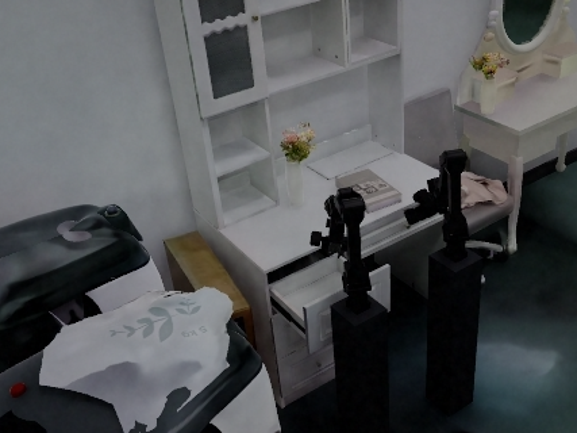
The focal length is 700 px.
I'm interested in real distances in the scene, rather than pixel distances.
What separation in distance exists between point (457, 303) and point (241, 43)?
125.8 centimetres

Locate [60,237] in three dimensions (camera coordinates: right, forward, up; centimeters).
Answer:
(-77.1, 236.9, -7.1)

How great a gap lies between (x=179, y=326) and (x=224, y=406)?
25.8cm

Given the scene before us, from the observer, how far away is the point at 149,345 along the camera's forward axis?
181.0cm

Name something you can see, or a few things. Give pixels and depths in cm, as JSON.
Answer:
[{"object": "cream vase", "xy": [489, 87], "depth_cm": 354.4}, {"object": "white vase", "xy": [296, 177], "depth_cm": 292.7}, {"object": "glass cabinet door", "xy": [233, 75], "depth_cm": 262.3}, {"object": "flowers", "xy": [480, 62], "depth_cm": 349.8}]

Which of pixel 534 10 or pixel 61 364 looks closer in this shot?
pixel 61 364

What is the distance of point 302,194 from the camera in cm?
298.2

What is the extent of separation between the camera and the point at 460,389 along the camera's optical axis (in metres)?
2.88

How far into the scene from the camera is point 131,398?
5.574 ft

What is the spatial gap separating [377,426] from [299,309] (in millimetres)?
534

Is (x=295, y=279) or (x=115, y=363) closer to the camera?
(x=115, y=363)

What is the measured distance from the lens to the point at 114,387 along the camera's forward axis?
5.616ft

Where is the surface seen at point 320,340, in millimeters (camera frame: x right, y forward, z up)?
(120, 2580, -457)

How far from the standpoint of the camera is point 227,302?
1976 mm

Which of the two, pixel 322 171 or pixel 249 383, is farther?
pixel 322 171

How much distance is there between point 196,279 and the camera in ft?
9.05

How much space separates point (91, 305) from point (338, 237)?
0.89 meters

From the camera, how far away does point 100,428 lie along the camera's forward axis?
164.4cm
